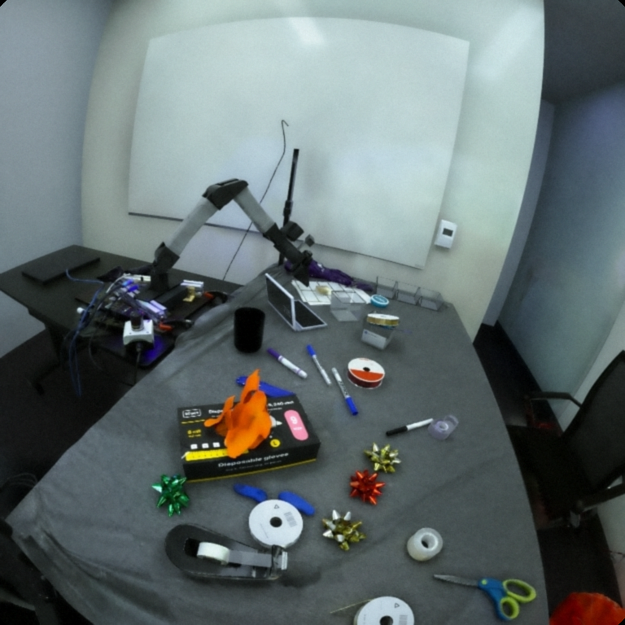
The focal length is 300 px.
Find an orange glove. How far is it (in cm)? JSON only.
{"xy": [251, 419], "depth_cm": 48.2}
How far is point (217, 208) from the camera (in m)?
0.877
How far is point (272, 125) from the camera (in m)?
1.275
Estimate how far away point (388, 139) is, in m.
1.185
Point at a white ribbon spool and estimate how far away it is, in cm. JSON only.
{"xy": [277, 512], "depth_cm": 39.5}
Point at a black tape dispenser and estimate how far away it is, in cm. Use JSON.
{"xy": [217, 552], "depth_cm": 28.3}
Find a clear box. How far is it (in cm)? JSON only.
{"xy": [343, 307], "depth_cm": 100.4}
